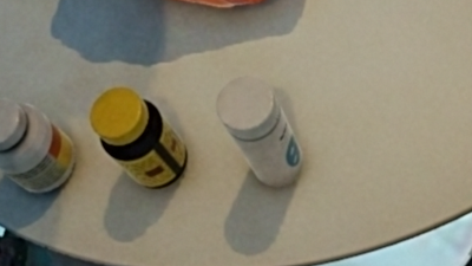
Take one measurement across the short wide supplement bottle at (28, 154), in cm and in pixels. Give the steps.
Physical size ≈ 5.5 cm
Endpoints: (10, 177), (54, 125)
Size in pixels = √((54 − 10)² + (177 − 125)²) = 68 px
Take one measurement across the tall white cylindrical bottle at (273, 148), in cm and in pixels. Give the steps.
Physical size ≈ 4.0 cm
Endpoints: (248, 163), (294, 137)
Size in pixels = √((294 − 248)² + (163 − 137)²) = 53 px
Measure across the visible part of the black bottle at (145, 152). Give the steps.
Physical size ≈ 5.0 cm
Endpoints: (125, 170), (173, 128)
Size in pixels = √((173 − 125)² + (170 − 128)²) = 64 px
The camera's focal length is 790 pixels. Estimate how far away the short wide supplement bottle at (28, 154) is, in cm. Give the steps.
Depth = focal length × physical size / size in pixels = 790 × 5.5 / 68 = 63.9 cm
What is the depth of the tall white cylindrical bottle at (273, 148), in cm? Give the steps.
Depth = focal length × physical size / size in pixels = 790 × 4.0 / 53 = 59.6 cm
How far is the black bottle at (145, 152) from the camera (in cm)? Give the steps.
Depth = focal length × physical size / size in pixels = 790 × 5.0 / 64 = 61.7 cm
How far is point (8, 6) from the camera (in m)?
0.81
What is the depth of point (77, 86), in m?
0.73
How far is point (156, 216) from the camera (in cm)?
64.6
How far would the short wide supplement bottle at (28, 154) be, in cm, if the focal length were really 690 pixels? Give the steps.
Depth = focal length × physical size / size in pixels = 690 × 5.5 / 68 = 55.8 cm
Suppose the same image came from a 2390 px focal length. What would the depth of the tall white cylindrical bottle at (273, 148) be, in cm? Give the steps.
Depth = focal length × physical size / size in pixels = 2390 × 4.0 / 53 = 180.4 cm
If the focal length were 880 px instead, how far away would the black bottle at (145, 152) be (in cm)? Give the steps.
Depth = focal length × physical size / size in pixels = 880 × 5.0 / 64 = 68.8 cm
